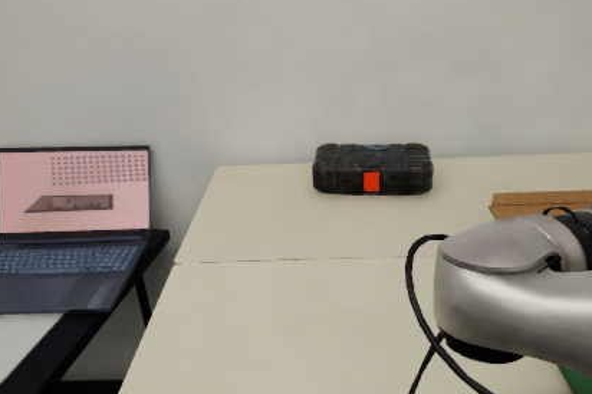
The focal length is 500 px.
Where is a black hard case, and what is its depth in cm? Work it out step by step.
Pixel: (348, 166)
Endpoints: (312, 168), (433, 168)
Size in pixels = 433 − 312 = 121 px
Physical size ≈ 24.9 cm
Depth = focal length × physical size / size in pixels = 500 × 24.9 / 121 = 102.9 cm
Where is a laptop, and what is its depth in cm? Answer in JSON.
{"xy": [79, 193], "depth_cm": 124.7}
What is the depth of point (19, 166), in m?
1.258
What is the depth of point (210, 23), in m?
1.112
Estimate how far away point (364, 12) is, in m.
1.083
